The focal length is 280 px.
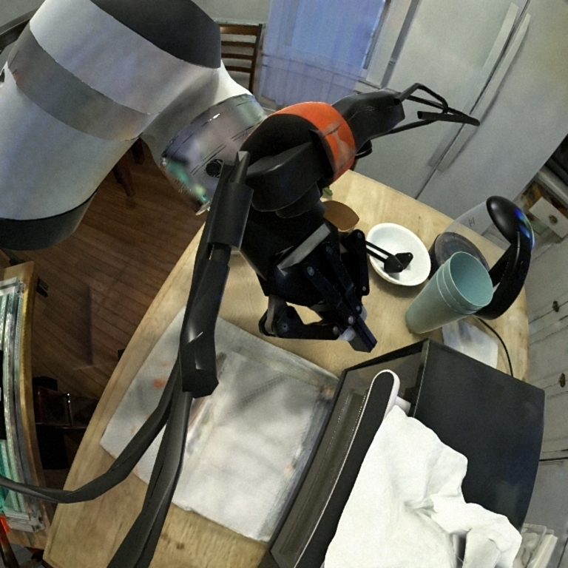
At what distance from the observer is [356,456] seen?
18.0cm

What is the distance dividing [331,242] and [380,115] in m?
0.110

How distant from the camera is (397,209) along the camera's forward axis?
608 millimetres

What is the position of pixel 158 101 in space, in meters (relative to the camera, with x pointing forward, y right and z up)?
(0.102, -0.058, 0.084)

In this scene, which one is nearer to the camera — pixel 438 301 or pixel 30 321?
pixel 438 301

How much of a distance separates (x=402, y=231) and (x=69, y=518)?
78.8 centimetres

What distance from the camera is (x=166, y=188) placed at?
1.712 metres

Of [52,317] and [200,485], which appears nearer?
[200,485]

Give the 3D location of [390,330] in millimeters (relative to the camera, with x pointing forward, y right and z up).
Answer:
(461, 185, -80)

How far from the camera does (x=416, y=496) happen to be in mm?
156

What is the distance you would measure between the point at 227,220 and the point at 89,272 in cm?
168.2

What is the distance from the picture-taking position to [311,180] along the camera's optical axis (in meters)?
0.109

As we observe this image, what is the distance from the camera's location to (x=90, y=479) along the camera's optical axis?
0.273m

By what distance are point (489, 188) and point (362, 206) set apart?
114.9 cm

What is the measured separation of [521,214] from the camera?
346 millimetres

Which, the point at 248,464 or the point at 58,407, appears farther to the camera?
the point at 58,407

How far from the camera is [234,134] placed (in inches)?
5.94
